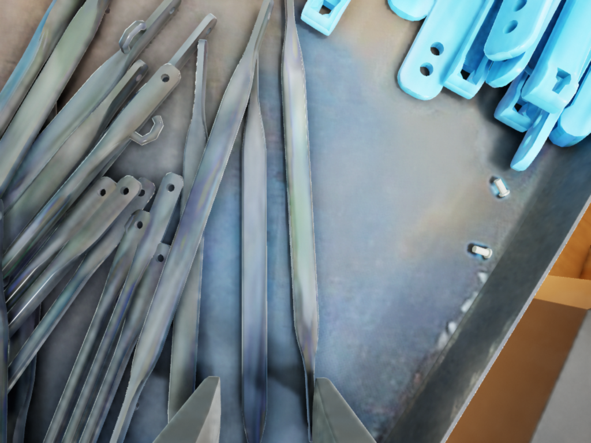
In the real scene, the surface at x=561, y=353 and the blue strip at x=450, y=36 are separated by 568 millimeters, point to point.
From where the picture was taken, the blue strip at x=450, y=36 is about 112 millimeters away.
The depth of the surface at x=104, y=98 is 105 millimeters.
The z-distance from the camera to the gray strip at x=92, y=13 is 105 millimeters.
